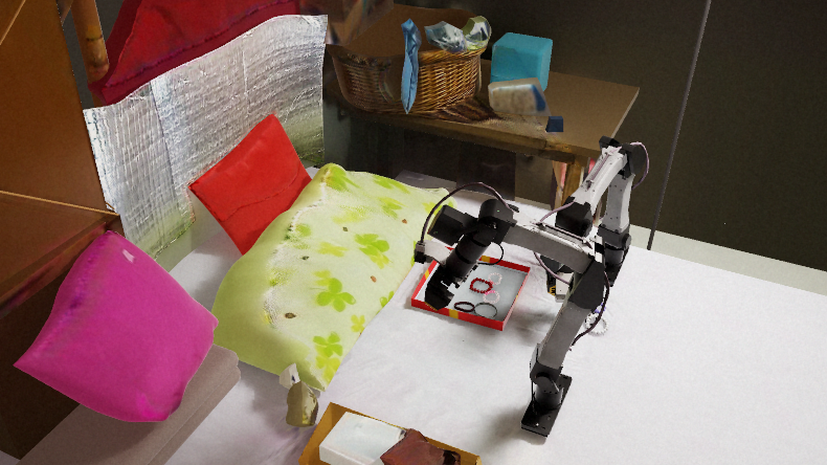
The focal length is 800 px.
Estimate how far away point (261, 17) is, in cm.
246.3
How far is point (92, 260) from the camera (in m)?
1.69
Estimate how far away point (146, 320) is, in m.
1.71
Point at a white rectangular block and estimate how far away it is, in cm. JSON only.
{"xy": [354, 440], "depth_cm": 179.6}
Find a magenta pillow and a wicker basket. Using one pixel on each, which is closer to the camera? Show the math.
Magenta pillow: pixel (133, 342), depth ≈ 166.7 cm
Wicker basket: pixel (370, 69), depth ≈ 250.6 cm
Compare the depths: 166.7 < 250.6
Answer: magenta pillow
